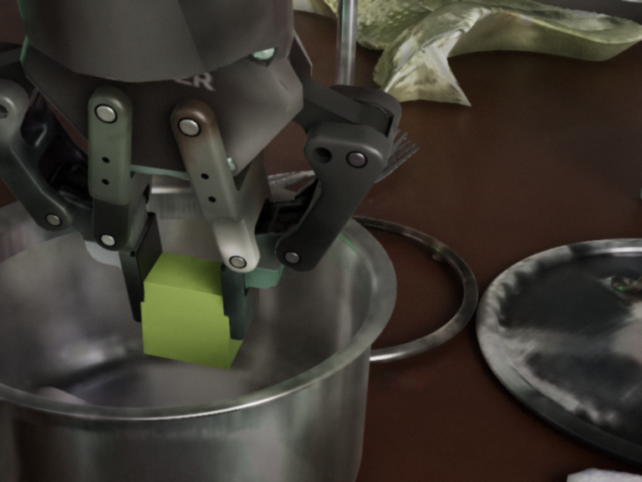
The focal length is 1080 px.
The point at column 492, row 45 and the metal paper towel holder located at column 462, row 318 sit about 40.0 centimeters from each other.
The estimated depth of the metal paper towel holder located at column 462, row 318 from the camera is 47.4 centimeters.
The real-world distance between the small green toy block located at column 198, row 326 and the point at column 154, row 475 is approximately 7.9 centimeters.
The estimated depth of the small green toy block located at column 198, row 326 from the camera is 37.6 centimeters.
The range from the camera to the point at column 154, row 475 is 30.5 centimeters.
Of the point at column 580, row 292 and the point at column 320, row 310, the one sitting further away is the point at column 580, row 292.
